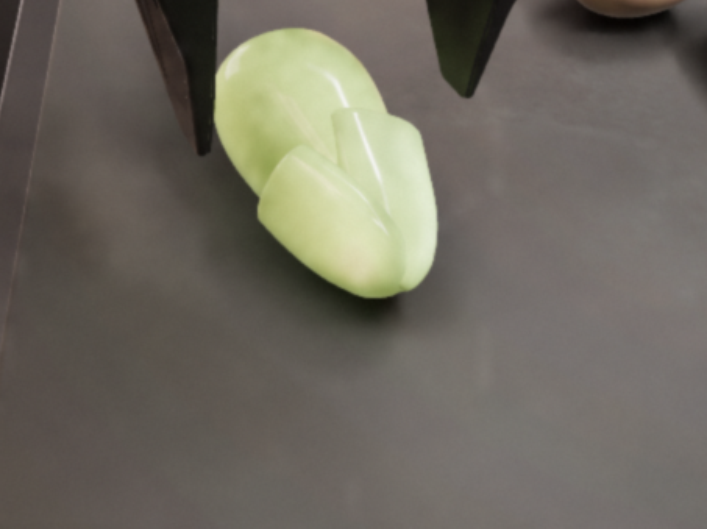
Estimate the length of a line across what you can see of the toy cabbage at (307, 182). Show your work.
Real span ≈ 4.4 cm
Opposite edges: (260, 222), (389, 114)
Apparent span = √((389 − 260)² + (222 − 114)²) = 168 px
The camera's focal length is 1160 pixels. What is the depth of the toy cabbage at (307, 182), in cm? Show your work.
Distance from the camera = focal length × real span / apparent span = 1160 × 4.4 / 168 = 30.4 cm
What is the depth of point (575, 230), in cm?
33.8
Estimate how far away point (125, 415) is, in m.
0.264
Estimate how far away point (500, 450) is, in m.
0.272
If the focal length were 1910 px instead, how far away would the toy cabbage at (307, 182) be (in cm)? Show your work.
Distance from the camera = focal length × real span / apparent span = 1910 × 4.4 / 168 = 50.0 cm
